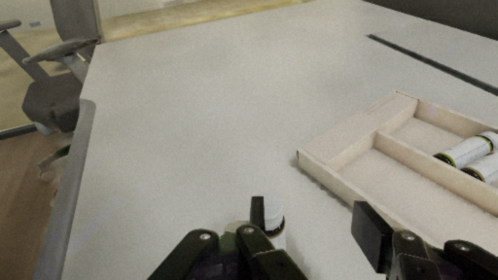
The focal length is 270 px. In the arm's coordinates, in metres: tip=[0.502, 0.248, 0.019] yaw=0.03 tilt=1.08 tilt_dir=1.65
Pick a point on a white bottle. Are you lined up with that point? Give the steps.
White bottle: pixel (475, 152)
Spot straight below the gripper: (302, 274)
Offset right in the image ≈ 0.182 m
Offset up in the image ≈ 0.108 m
Image right, in the arm's axes = (cos(yaw), sin(yaw)) = (cos(0.03), sin(0.03)) = (1.000, 0.030)
Image up, in the arm's axes = (-sin(yaw), cos(yaw)) = (-0.030, 1.000)
Move = offset right × image right + offset up × image up = 0.182 × (1.000, 0.030) + 0.108 × (-0.030, 1.000) = (0.179, 0.113) m
New position = tip + move = (0.502, 0.248) + (0.179, 0.113) = (0.681, 0.361) m
Distance to move = √(0.179² + 0.113²) = 0.212 m
Lined up (within 0.02 m)? 0.212 ≥ 0.02, so no
